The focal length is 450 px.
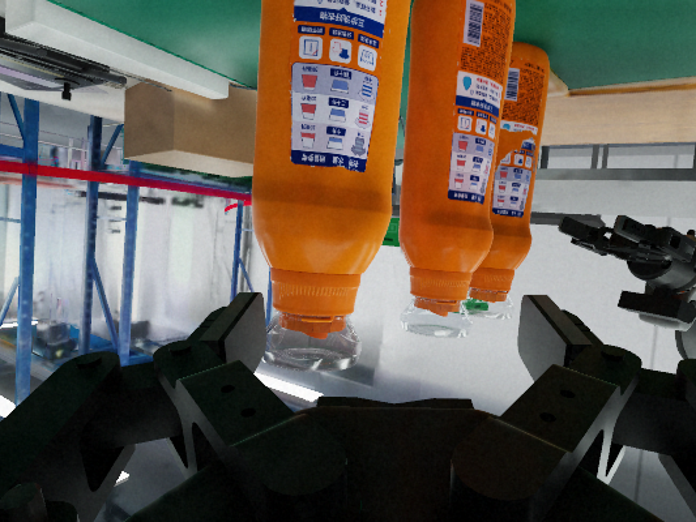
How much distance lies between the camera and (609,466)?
0.094 m

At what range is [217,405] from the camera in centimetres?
7.9

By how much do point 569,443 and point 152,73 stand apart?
2.335ft

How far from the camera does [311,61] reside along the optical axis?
0.796ft

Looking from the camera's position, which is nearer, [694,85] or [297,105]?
[297,105]

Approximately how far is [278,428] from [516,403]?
4.0 cm

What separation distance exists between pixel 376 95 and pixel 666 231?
0.428m

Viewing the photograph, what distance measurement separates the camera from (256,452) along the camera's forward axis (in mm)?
64

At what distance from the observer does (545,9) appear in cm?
40.8

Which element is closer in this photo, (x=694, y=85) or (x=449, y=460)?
(x=449, y=460)

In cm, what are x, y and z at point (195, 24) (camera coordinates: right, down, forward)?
(-17.2, -26.8, 52.1)

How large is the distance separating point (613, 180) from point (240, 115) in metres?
1.177

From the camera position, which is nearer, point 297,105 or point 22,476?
point 22,476

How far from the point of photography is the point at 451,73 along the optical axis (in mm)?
354

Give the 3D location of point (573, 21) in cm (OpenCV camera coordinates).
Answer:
(21.7, -23.1, 42.3)

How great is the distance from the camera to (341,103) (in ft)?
0.807

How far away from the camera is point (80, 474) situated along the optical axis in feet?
0.290

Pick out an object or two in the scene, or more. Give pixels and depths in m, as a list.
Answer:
- orange bottle [315,205]: 0.244 m
